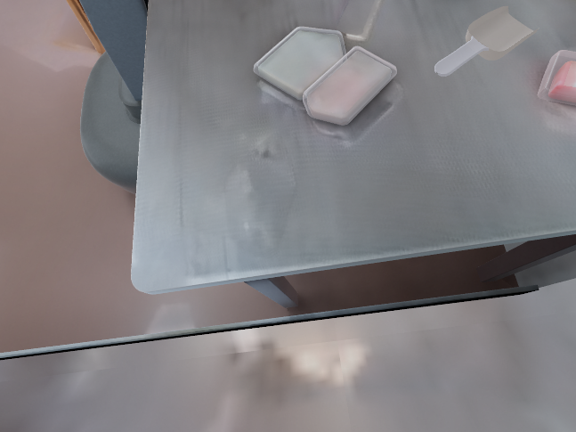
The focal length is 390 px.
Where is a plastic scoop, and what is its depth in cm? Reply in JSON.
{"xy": [498, 37], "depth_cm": 47.8}
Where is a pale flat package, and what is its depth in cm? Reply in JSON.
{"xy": [320, 48], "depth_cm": 49.1}
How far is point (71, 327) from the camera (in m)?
1.144
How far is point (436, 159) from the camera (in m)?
0.425
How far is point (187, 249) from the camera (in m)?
0.420
